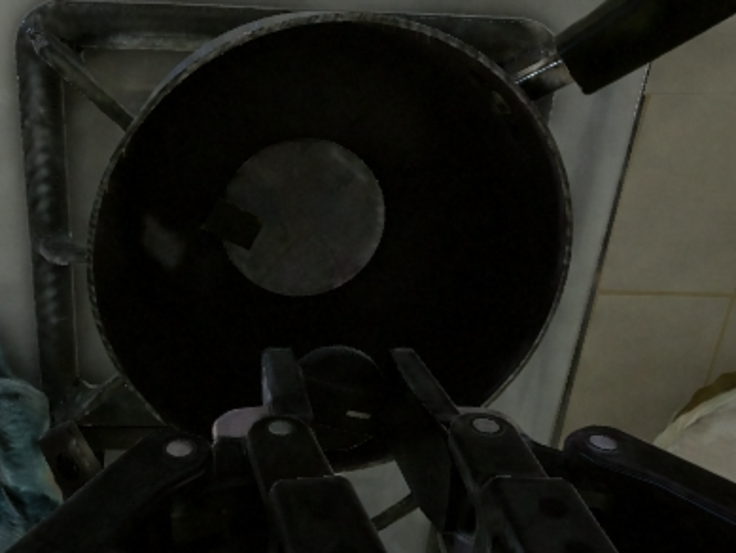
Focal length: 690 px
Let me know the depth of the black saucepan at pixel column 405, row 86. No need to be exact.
32 cm.

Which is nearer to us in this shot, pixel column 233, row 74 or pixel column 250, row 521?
Pixel column 250, row 521.

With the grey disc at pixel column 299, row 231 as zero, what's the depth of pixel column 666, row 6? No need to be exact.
-10 cm.

